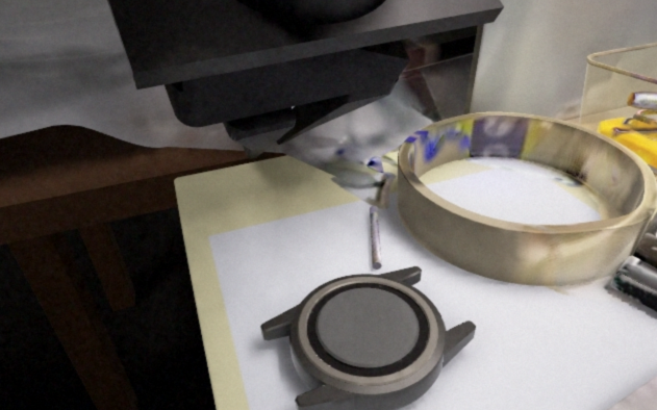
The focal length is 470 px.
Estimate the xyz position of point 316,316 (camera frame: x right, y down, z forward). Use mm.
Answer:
(-3, 30, 127)

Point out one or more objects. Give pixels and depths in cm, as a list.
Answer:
- dark grey watch case [369, 341]: 11.8 cm
- steel pin [377, 262]: 15.3 cm

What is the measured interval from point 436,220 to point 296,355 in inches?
2.52

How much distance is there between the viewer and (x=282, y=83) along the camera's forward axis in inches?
5.13

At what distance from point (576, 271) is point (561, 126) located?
76mm

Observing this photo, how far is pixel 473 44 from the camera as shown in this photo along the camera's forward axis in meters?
0.262

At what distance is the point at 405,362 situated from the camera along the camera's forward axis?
0.114 meters

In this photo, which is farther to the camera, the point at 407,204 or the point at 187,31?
the point at 407,204

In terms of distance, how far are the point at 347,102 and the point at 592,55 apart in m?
0.127

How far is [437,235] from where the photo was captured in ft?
0.507

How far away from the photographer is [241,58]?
11.0cm

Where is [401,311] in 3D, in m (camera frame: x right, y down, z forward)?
(0.019, 0.028, 0.126)

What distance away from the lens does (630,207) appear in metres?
0.164

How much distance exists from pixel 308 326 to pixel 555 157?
0.450 ft

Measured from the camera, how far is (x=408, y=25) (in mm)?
124

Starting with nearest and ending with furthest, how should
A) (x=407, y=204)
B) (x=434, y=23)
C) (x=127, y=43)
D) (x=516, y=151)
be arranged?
(x=127, y=43) → (x=434, y=23) → (x=407, y=204) → (x=516, y=151)

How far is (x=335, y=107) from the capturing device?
0.156 metres

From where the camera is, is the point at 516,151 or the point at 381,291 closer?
the point at 381,291
